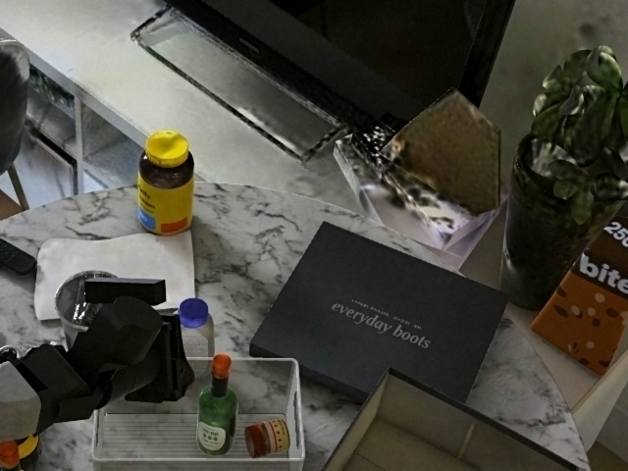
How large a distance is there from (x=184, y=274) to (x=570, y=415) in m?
0.59

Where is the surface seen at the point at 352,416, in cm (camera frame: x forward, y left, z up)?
(164.3, -5.3, -24.8)

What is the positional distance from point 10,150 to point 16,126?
0.216 ft

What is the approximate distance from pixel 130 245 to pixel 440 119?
54.8cm

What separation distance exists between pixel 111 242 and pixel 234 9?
25.79 inches

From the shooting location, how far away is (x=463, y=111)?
1922mm

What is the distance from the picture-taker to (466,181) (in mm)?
1959

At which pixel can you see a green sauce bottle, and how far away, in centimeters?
(218,443), 154.4 centimeters

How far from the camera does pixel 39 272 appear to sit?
5.735ft

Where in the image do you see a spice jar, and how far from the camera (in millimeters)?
(269, 440), 1553 millimeters

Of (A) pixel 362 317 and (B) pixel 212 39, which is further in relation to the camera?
(B) pixel 212 39

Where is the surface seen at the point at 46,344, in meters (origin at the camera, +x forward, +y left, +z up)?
(1.247, 0.278, -0.114)

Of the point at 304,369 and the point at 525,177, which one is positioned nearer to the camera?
the point at 304,369

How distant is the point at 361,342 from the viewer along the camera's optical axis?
5.535ft

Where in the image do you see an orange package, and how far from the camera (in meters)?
(568,318), 1.865 meters

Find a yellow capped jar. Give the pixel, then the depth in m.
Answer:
[165, 183], 1.736 m

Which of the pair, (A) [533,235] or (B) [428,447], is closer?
(B) [428,447]

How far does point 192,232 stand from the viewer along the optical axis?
183.9 centimetres

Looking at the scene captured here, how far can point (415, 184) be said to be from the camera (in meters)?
2.06

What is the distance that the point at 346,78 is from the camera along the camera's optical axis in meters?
2.15

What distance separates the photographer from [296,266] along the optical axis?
5.800 ft

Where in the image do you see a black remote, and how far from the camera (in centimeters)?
(14, 262), 174.2 centimeters
